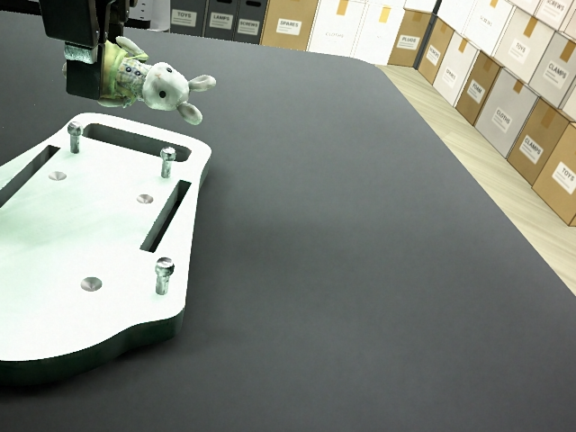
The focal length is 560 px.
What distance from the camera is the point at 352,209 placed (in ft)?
1.725

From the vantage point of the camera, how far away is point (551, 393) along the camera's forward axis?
1.293 feet

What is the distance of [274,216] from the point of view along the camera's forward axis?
48.9cm

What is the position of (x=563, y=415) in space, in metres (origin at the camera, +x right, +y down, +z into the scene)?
(0.188, 0.136, 0.381)

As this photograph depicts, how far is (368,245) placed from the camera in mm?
486

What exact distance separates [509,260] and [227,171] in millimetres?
276

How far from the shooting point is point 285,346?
0.374 m

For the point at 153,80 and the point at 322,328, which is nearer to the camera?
the point at 153,80

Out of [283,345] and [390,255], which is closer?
[283,345]

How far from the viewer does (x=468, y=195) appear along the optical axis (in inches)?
23.50

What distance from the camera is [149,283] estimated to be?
362mm

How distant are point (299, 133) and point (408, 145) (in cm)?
13.6

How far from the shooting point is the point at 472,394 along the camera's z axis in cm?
37.7

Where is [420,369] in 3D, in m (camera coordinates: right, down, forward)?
(0.092, 0.106, 0.385)

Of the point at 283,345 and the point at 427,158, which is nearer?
the point at 283,345

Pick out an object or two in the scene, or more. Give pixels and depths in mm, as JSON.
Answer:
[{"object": "white bunny toy", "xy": [127, 84], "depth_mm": 369}, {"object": "thick plate", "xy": [53, 264], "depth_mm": 357}]

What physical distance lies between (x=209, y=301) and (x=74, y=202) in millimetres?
125

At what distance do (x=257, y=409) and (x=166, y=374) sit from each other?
5.9 centimetres
